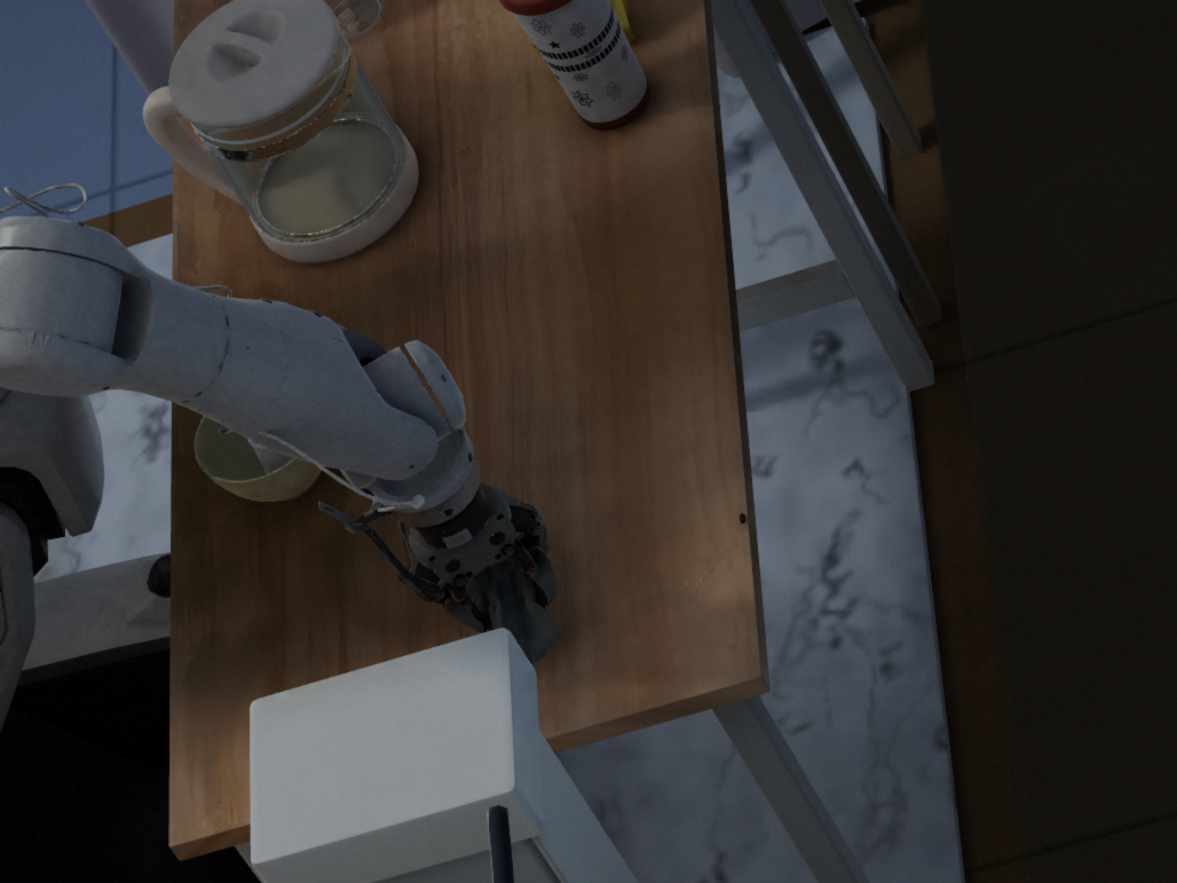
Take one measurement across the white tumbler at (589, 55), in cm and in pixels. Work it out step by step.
Actual span ≈ 6.6 cm
Edge pixels: (556, 77), (623, 34)
Span in pixels = √((623 - 556)² + (77 - 34)²) = 80 px
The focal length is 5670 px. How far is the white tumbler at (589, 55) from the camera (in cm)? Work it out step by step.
Depth = focal length · actual span / span in pixels = 5670 · 6.6 / 80 = 467.8 cm
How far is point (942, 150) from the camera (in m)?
5.629
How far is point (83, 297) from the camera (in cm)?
392.7
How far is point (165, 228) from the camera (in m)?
5.971
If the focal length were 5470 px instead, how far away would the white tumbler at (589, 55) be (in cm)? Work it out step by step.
Depth = focal length · actual span / span in pixels = 5470 · 6.6 / 80 = 451.3 cm
